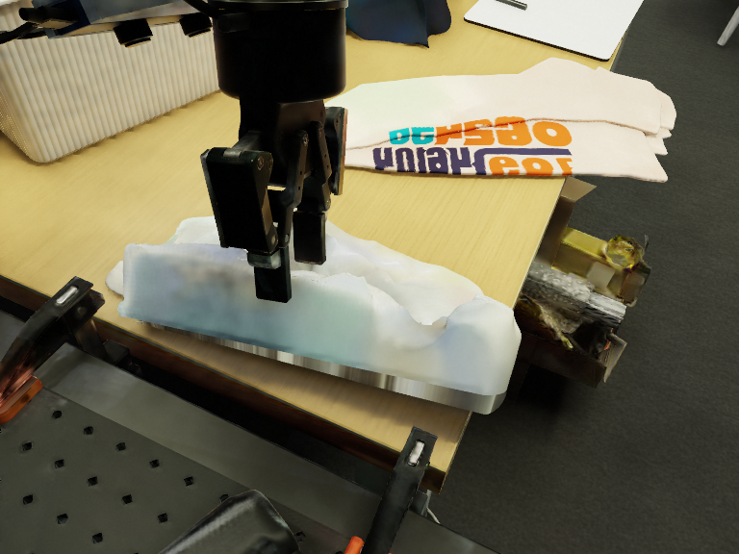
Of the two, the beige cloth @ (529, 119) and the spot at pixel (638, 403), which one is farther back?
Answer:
Measured from the camera, the farther of the beige cloth @ (529, 119) and the spot at pixel (638, 403) is the spot at pixel (638, 403).
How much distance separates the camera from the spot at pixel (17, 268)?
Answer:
The scene depth at the spot at pixel (17, 268) is 54.6 cm.
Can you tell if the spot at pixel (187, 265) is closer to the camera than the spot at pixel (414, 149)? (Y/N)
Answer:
Y
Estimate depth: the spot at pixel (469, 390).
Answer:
From where the picture was taken, the spot at pixel (469, 390) is about 41.0 cm away.
